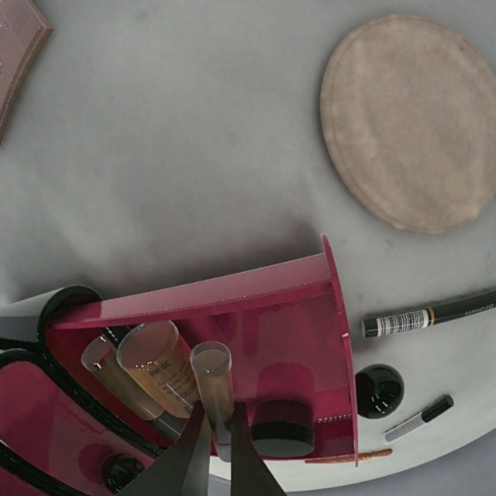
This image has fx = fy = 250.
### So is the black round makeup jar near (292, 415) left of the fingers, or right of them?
right

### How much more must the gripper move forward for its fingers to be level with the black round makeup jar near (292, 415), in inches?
1.4 inches

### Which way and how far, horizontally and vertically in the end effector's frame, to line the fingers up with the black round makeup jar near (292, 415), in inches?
right 1.6 inches, down 1.2 inches

